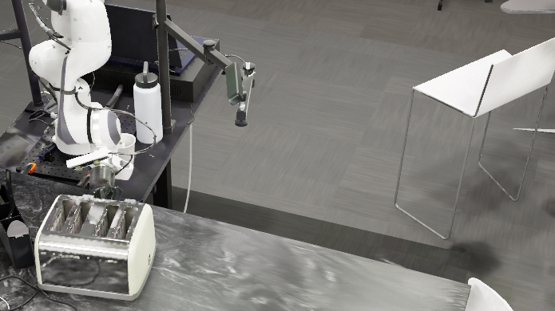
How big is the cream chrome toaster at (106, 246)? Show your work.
Real size ≈ 33.1 cm
Endpoints: (36, 238), (154, 253)
Size in pixels = sqrt((154 - 36)^2 + (253 - 238)^2) = 119 px
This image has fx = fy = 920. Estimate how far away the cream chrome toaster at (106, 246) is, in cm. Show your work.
Depth = focal length * real size / size in pixels = 920 * 33.1 / 119 = 255.9 cm
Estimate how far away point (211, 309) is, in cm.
243.8
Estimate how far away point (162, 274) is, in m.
2.545
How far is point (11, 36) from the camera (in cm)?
317.4
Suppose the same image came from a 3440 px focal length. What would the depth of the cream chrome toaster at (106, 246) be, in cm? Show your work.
Depth = focal length * real size / size in pixels = 3440 * 33.1 / 119 = 956.8 cm
